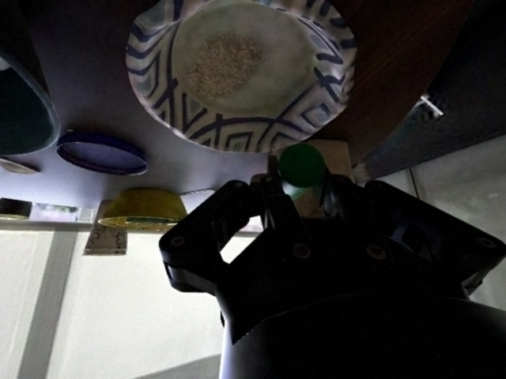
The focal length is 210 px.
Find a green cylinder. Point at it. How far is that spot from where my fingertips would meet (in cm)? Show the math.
Where the fingertips would meet: at (292, 166), depth ≈ 16.8 cm
Green cylinder: at (307, 171), depth ≈ 13.0 cm
Forward = object depth − fingertip depth = 13.0 − 16.8 = -3.8 cm
Right of the fingertips ≈ 0.2 cm
Down from the fingertips ≈ 0.7 cm
Total distance = √(forward² + right² + down²) = √((-3.8)² + 0.2² + 0.7²) = 3.9 cm
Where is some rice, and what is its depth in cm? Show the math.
Location: (232, 65)
Edge pixels: (206, 46), (245, 81)
Span in pixels = √((245 − 206)² + (81 − 46)²) = 52 px
Physical span ≈ 3.9 cm
Depth = focal length × physical span / span in pixels = 210 × 3.9 / 52 = 15.8 cm
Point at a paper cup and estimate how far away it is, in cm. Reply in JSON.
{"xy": [92, 252], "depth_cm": 45.0}
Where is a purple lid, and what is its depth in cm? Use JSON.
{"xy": [93, 154], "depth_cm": 28.4}
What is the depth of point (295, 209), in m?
0.092
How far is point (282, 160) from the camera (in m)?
0.131
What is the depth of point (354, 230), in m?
0.081
